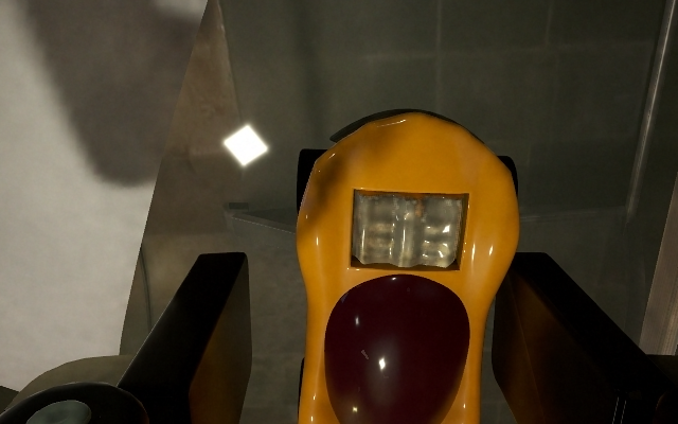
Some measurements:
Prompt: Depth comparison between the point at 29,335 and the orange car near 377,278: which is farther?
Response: Probably the point at 29,335.

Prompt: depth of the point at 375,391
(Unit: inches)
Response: Depth: 3.2 inches.

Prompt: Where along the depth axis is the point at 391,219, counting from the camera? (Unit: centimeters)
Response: The depth is 7.5 centimeters.

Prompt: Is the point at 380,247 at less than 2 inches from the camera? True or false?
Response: False.

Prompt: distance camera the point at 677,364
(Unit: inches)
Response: Around 2.5 inches.

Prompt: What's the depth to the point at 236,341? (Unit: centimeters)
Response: Roughly 8.0 centimeters from the viewpoint.

